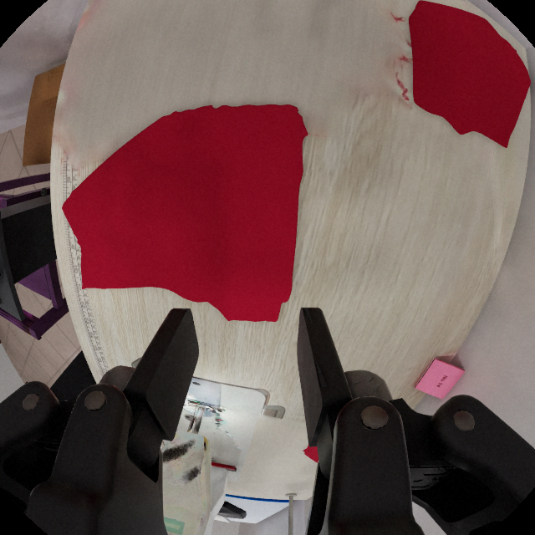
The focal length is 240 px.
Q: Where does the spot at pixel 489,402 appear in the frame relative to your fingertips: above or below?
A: below
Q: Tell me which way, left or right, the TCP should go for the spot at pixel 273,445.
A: right
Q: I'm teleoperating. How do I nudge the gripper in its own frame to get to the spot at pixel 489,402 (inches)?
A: right 10.5 inches, down 6.2 inches and forward 0.9 inches
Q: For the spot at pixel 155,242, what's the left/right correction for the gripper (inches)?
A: left 3.7 inches
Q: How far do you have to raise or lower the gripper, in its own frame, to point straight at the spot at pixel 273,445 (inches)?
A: down 14.6 inches
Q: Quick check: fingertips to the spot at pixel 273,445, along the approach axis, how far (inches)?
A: approximately 5.1 inches
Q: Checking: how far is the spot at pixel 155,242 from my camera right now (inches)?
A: approximately 7.9 inches
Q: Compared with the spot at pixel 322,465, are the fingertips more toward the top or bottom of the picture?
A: top
